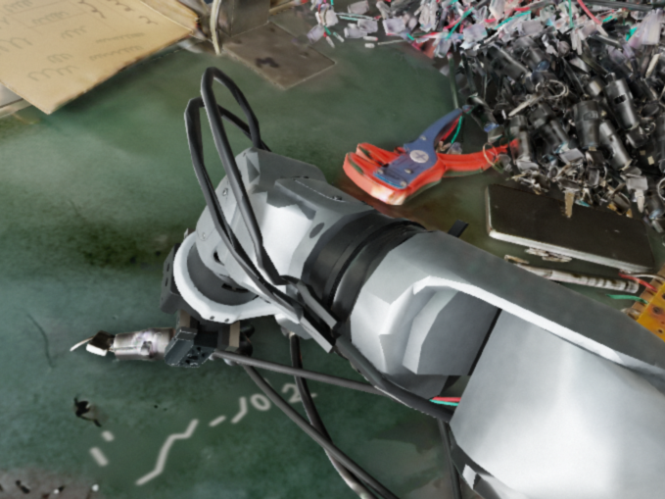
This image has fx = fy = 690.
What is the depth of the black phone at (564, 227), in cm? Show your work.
Actual size ≈ 17.5 cm
Endpoints: (485, 208), (652, 250)
Apparent size = √((652 − 485)² + (250 − 208)²) = 172 px
Distance = focal length × actual size ÷ apparent size = 690 × 17.5 ÷ 172 = 70.2 cm
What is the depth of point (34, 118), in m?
0.696
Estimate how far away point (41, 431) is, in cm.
47.9
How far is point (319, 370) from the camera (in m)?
0.551
